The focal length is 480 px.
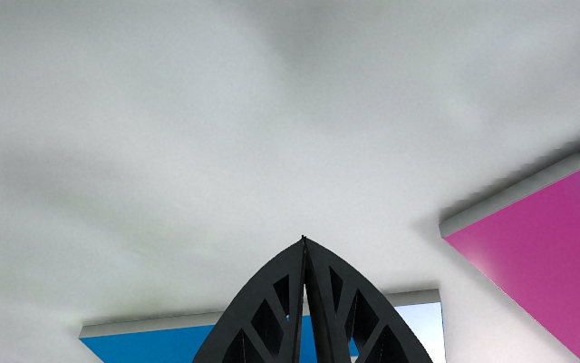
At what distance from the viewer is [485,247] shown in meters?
0.197

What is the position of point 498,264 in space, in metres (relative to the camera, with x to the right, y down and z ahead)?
(0.089, 0.035, 0.204)

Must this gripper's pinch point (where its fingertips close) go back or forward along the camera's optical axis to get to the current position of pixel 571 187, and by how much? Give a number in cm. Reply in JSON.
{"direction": "forward", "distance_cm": 2.7}

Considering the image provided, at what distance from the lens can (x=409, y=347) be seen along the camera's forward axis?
0.106 meters

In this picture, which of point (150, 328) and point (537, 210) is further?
point (150, 328)

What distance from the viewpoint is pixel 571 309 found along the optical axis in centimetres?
22.4

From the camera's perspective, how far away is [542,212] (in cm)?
18.2

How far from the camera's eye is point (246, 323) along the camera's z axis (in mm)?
112

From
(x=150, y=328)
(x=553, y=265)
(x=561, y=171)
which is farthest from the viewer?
(x=150, y=328)

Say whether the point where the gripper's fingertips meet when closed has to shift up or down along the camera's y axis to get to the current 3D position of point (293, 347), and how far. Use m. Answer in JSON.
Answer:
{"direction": "down", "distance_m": 0.021}

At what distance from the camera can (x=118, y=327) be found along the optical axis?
0.263 meters

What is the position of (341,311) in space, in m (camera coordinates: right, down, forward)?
(0.012, 0.031, 0.115)

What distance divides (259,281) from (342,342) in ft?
0.096

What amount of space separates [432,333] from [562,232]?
3.43 inches

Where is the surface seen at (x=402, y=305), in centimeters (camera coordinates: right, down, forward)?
(5.4, 5.9, 22.9)

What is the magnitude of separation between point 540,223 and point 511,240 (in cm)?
1.3

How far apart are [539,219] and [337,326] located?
0.375 ft

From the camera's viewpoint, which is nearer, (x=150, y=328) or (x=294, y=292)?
(x=294, y=292)

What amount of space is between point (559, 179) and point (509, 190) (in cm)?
1.8

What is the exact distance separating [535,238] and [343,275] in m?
0.105

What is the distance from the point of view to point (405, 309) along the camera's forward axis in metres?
0.231

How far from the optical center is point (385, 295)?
235 millimetres

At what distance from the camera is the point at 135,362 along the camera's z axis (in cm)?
28.1

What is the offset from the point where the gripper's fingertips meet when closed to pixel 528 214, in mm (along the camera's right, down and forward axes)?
(87, -3, 37)

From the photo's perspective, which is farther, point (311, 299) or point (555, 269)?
point (555, 269)

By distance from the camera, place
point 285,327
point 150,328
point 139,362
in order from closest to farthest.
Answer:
point 285,327 < point 150,328 < point 139,362

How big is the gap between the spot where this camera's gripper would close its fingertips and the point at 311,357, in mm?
147
